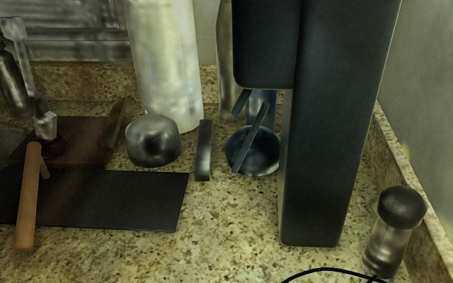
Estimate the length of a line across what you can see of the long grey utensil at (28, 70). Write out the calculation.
Actual span ≈ 24.1 cm
Opposite edges: (11, 16), (51, 140)
Span in the image = √((51 − 11)² + (140 − 16)²) = 130 px
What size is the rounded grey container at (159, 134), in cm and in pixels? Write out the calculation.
Actual span ≈ 11.2 cm
Opposite edges: (126, 145), (179, 136)
Span in the image = √((179 − 126)² + (145 − 136)²) = 54 px
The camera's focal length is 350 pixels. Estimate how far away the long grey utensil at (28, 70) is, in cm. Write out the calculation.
Distance = focal length × actual span ÷ span in the image = 350 × 24.1 ÷ 130 = 64.9 cm
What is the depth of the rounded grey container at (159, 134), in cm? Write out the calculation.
Distance = focal length × actual span ÷ span in the image = 350 × 11.2 ÷ 54 = 72.6 cm
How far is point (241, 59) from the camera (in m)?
0.385
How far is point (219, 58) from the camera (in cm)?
77.4
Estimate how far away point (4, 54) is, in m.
0.827
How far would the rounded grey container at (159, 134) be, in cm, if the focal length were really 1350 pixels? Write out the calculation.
Distance = focal length × actual span ÷ span in the image = 1350 × 11.2 ÷ 54 = 280.0 cm
